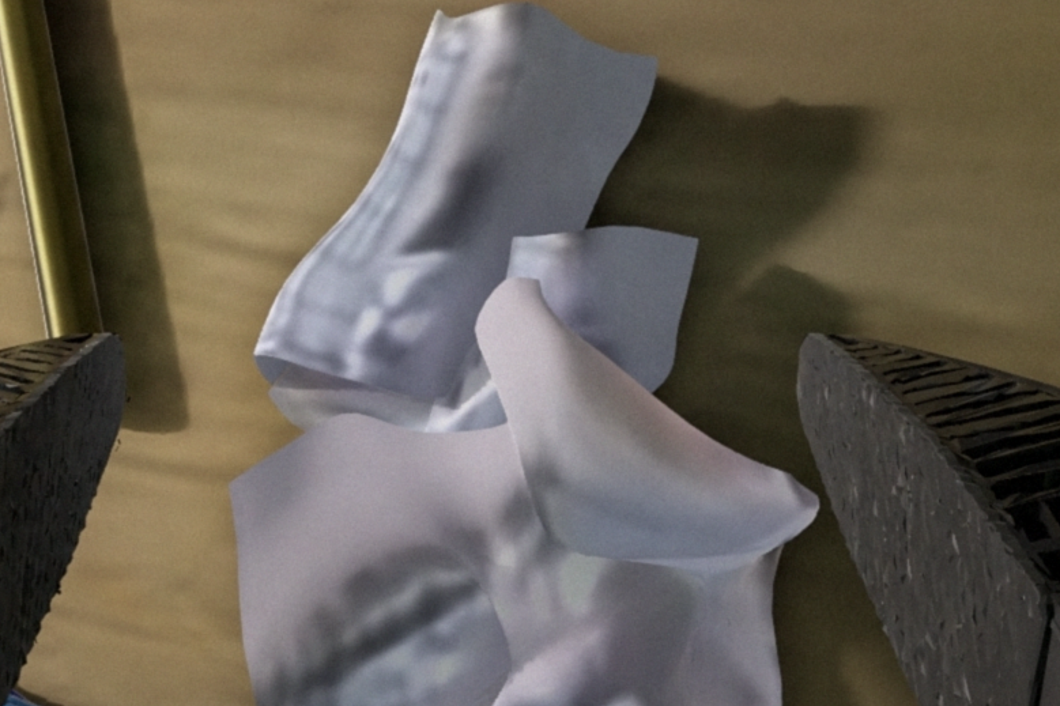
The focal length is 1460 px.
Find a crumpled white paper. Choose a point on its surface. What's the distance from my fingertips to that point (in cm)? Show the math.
Where the fingertips would meet: at (461, 322), depth ≈ 19.7 cm
Crumpled white paper: at (610, 620), depth ≈ 20.2 cm
Ahead = object depth - fingertip depth = 20.2 - 19.7 = 0.5 cm
Right of the fingertips ≈ 2.1 cm
Down from the fingertips ≈ 4.2 cm
Total distance = √(ahead² + right² + down²) = √(0.5² + 2.1² + 4.2²) = 4.7 cm
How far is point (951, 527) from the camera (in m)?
0.13
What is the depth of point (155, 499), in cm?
22.8
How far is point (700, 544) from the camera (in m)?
0.20
